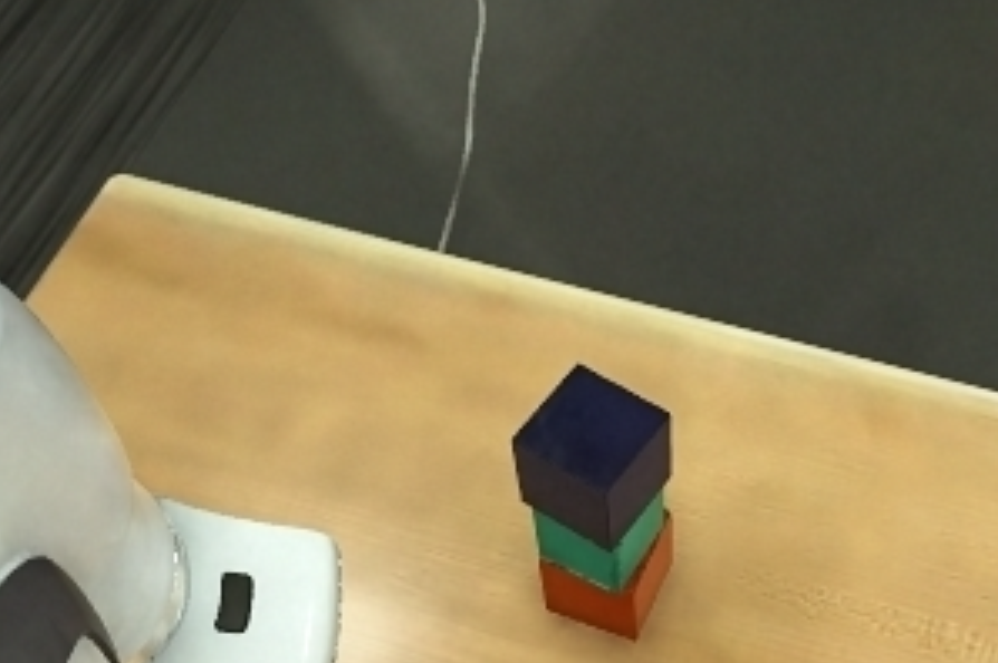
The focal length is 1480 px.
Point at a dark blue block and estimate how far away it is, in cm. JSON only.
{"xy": [591, 443], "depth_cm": 62.7}
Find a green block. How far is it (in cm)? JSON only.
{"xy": [621, 557], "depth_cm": 67.0}
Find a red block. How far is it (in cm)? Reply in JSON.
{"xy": [617, 621], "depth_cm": 73.0}
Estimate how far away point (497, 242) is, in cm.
220.1
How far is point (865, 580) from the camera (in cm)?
76.0
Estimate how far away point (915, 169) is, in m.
2.276
